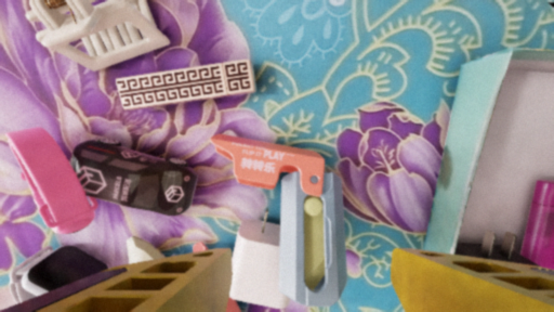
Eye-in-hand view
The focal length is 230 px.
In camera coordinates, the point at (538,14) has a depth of 135 millimetres.
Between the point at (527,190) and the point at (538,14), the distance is 109 millimetres.
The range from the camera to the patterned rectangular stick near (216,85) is 132 millimetres.
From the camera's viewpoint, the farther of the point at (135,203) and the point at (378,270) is the point at (378,270).
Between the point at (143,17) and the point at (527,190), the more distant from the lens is the point at (527,190).
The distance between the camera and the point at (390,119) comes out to 150 millimetres.
